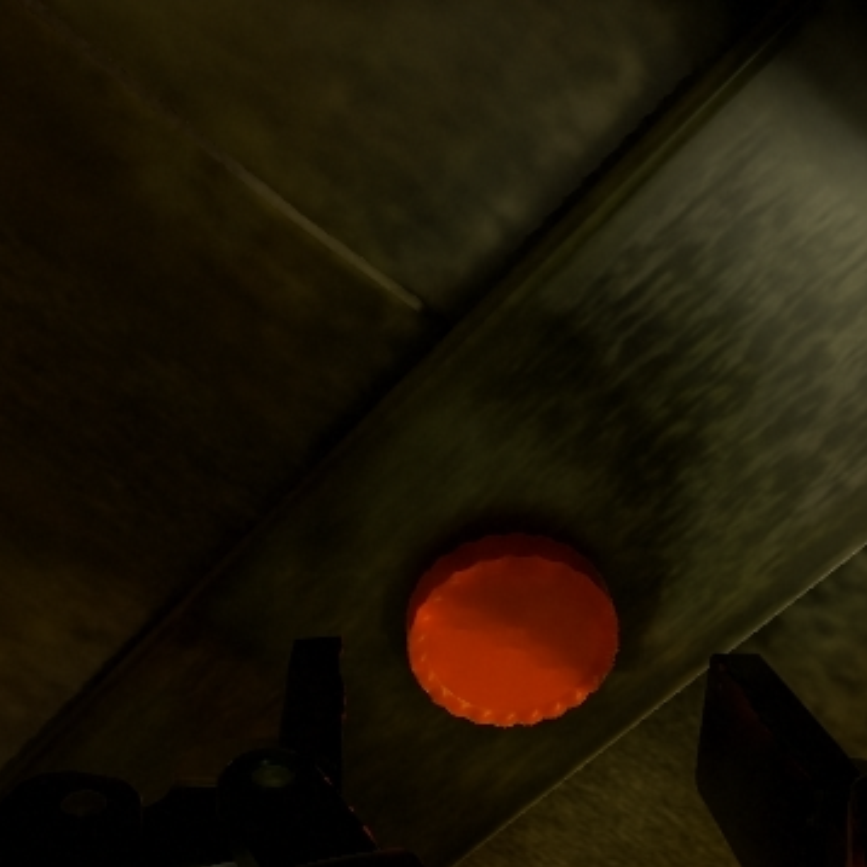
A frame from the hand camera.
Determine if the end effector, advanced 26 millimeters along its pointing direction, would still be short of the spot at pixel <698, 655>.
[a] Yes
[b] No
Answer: b
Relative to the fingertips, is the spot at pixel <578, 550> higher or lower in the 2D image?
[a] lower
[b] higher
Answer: b
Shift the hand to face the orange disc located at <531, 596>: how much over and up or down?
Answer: 2 millimeters right; 14 millimeters up.
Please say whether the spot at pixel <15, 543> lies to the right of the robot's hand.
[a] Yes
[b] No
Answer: b
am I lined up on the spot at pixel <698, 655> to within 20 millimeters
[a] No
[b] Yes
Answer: a
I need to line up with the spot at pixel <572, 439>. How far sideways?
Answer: 8 millimeters right.
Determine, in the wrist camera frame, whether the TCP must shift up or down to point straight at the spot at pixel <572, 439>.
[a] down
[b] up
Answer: b
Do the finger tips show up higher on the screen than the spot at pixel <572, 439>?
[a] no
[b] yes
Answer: a
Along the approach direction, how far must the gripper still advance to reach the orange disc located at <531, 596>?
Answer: 5 millimeters.
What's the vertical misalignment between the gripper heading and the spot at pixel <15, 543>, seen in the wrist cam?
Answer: 18 millimeters up.
